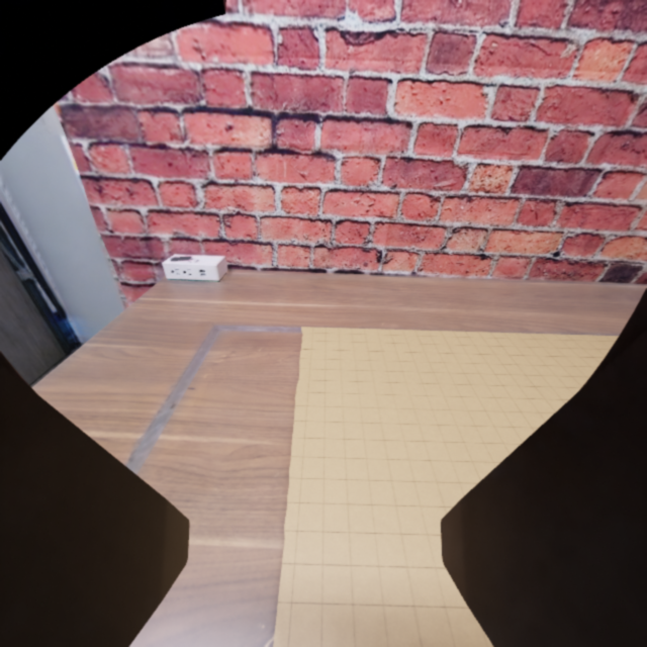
### Is pixel (x=285, y=171) or pixel (x=129, y=342) the nearer one?
pixel (x=129, y=342)

### closer to camera: pixel (x=144, y=588) or pixel (x=379, y=144)?
pixel (x=144, y=588)

### depth check: pixel (x=135, y=326) vs pixel (x=616, y=178), which is farther
pixel (x=616, y=178)

